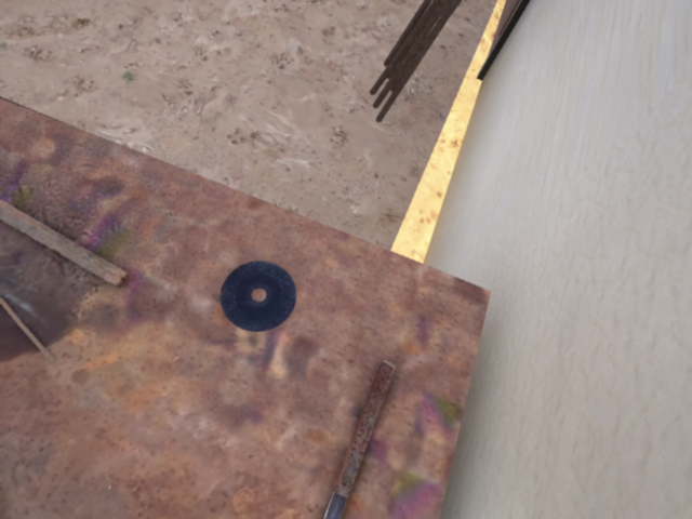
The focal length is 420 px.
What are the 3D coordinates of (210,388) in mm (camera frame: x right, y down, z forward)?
(-184, 175, 576)

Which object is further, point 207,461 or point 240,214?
point 240,214

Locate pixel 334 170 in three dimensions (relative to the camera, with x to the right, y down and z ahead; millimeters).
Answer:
(-48, -373, 1776)

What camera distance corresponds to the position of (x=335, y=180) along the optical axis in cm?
175.7

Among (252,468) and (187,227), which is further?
(187,227)

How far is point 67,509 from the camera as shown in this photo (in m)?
0.500

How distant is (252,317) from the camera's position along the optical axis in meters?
0.622

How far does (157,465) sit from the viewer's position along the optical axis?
1.743 ft

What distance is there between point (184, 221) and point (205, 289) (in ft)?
0.399

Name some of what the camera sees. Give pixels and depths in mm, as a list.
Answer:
- long metal bar (343, 489): 532 mm
- thin bent rod (2, 303): 579 mm
- black disc (255, 270): 652 mm
- flat brown strip (28, 225): 619 mm

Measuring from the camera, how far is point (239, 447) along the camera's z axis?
0.553m

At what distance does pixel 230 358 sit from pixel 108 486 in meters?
0.203

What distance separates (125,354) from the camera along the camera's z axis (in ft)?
1.898

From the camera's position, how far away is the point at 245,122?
180.7 cm

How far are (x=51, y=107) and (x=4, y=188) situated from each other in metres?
1.328

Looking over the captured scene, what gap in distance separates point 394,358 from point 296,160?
1297 mm

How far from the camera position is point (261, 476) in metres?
0.543

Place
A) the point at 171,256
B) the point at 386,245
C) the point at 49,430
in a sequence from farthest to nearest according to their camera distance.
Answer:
the point at 386,245, the point at 171,256, the point at 49,430
